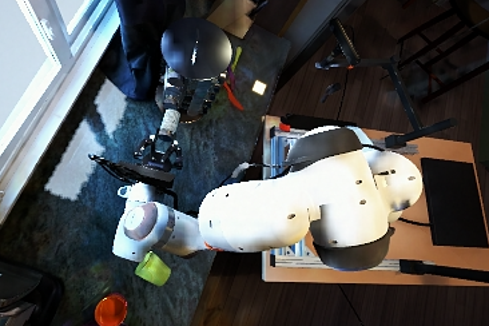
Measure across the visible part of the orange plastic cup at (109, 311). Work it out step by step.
Real size: about 8.6 cm
Endpoints: (95, 311), (125, 311)
Apparent size = 125 - 95 = 30 px
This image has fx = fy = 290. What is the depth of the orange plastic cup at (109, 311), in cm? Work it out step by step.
Depth = focal length * real size / apparent size = 290 * 8.6 / 30 = 83.1 cm
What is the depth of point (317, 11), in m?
1.111
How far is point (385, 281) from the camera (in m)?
1.077
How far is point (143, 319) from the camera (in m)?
0.868
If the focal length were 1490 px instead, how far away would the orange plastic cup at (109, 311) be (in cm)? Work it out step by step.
Depth = focal length * real size / apparent size = 1490 * 8.6 / 30 = 427.1 cm
